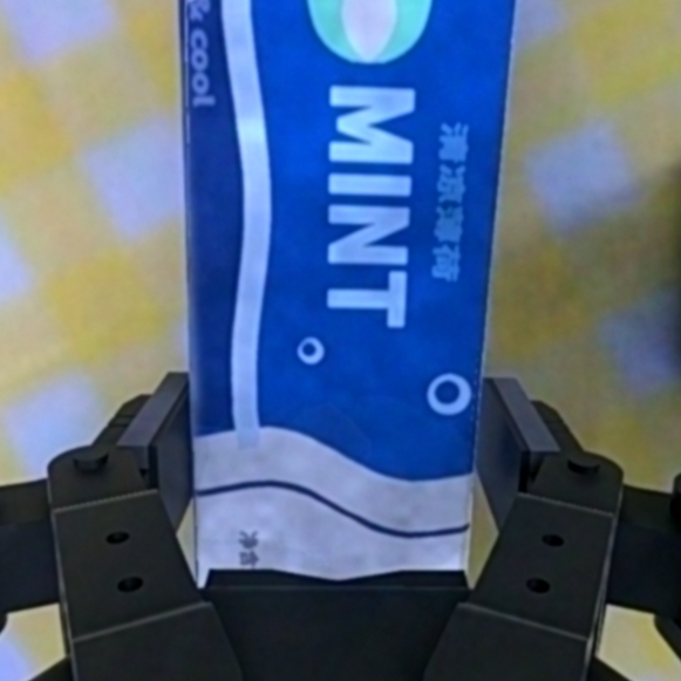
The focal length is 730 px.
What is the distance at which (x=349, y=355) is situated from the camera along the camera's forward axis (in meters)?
0.14

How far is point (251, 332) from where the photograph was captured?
0.13m

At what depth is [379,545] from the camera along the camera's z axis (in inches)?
5.84

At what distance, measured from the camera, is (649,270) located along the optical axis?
0.666 feet

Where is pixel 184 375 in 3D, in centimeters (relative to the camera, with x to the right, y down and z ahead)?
(-3.1, 0.6, 14.9)

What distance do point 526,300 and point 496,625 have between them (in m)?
0.15

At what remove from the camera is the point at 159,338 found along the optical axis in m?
0.21

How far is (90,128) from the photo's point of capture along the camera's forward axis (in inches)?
7.89

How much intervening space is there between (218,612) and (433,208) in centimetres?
7.4

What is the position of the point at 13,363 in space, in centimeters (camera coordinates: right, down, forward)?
(-9.1, 0.6, 21.2)

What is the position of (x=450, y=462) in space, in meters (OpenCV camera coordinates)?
(0.022, 0.023, 0.142)

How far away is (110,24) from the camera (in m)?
0.20

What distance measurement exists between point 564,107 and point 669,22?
0.122 feet

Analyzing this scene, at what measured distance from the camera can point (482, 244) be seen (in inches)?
4.99

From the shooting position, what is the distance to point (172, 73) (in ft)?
0.65
